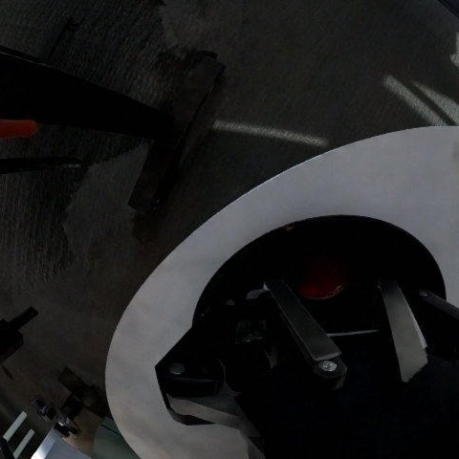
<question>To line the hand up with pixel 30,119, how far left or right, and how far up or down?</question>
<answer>Left 39.3 cm and up 18.0 cm</answer>
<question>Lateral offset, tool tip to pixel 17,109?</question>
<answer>Left 38.9 cm</answer>
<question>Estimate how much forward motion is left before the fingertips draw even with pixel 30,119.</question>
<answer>11.4 cm</answer>
